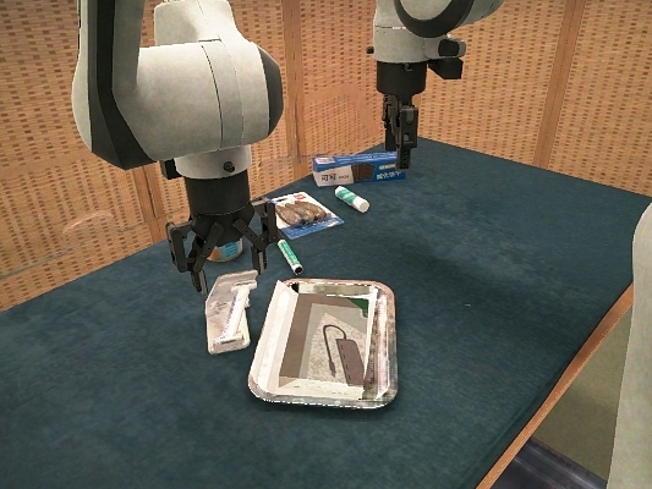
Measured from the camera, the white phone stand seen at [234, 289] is 650 mm away.
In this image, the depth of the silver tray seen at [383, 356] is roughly 659 mm.
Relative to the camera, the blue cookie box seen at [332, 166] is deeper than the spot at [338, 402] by 547 mm.
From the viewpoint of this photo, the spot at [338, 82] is 1613 mm away.
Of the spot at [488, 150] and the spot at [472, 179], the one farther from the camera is the spot at [488, 150].
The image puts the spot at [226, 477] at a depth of 520 mm.
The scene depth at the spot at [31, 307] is 776 mm.
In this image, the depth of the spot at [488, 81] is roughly 1781 mm.
